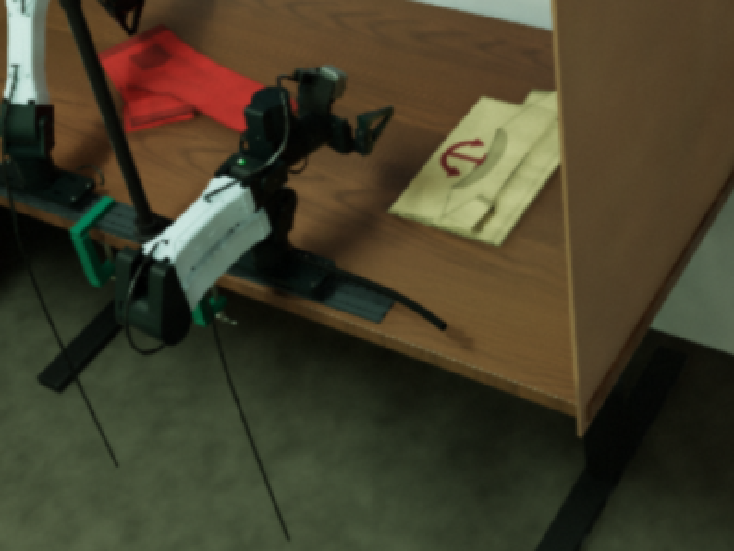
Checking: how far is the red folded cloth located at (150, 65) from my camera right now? 2.5 m.
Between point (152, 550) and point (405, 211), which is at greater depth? Point (152, 550).
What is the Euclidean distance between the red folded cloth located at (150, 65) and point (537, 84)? 0.8 m.
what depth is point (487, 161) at 2.1 m.
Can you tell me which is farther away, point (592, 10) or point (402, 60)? Point (402, 60).
